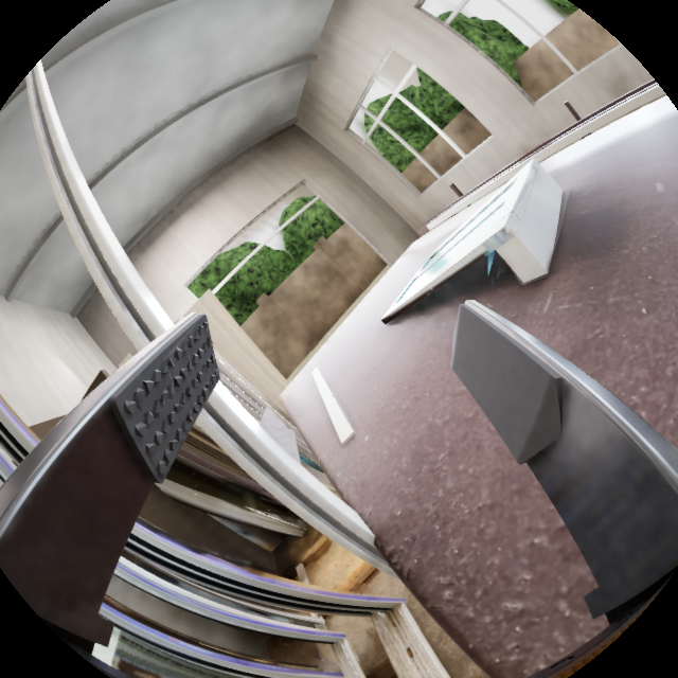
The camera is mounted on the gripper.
Prompt: distance camera the surface at (352, 461)
No need to be exact. Spell it out.
Response: forty centimetres

Prompt: How far is the white strip at (342, 428) beyond the small white box at (529, 206) as seen from the camera? No need to be exact. Spell it out.
Response: fifteen centimetres

Prompt: Could you tell me how far apart the white strip at (342, 428) and the small white box at (529, 206) really are? No need to be exact. Spell it out.
Response: fifty centimetres

Prompt: The surface at (397, 321) is how far from the camera? No need to be exact. Spell it out.
Response: seventy-two centimetres

Prompt: Say the depth of the surface at (461, 259). No need to be exact. Spell it out.
Response: forty-one centimetres

Prompt: Estimate the camera's range to the surface at (638, 266). No need to be exact. Spell it out.
Response: seventeen centimetres

Prompt: delta depth the surface at (551, 206) vs the surface at (636, 354)? No need to be exact. Spell it out.
Response: twenty-four centimetres

Prompt: Please report the distance between the lens and the surface at (305, 425). No need to be exact. Spell it out.
Response: sixty-eight centimetres

